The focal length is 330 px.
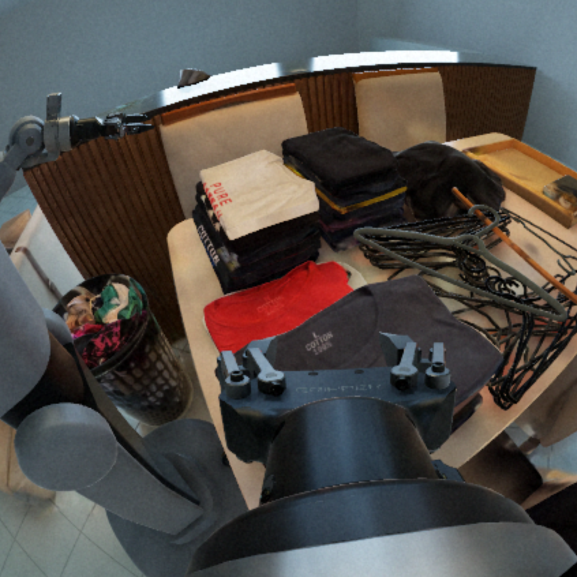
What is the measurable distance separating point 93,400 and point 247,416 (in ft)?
1.289

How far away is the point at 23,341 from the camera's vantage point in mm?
265

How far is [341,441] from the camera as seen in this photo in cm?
6.9

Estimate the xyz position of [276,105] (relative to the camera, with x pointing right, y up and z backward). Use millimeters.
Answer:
(-47, 546, -872)

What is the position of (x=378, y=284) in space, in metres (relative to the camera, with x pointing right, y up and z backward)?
(0.119, 0.005, -0.420)

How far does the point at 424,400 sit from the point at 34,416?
39.8 centimetres

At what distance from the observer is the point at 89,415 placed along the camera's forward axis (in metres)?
0.327

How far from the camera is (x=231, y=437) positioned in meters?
0.116

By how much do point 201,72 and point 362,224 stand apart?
0.820m

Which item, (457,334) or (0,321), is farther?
(457,334)

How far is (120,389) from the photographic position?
905 mm

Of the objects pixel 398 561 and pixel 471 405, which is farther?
pixel 471 405

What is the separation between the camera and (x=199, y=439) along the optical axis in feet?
3.068

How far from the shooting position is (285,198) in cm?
57.6

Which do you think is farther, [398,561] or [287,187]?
[287,187]

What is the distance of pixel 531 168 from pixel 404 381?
113.9cm

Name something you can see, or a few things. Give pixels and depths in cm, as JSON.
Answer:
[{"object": "gray plastic hanger", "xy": [487, 255], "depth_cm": 50.2}]

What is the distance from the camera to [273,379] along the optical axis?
120mm
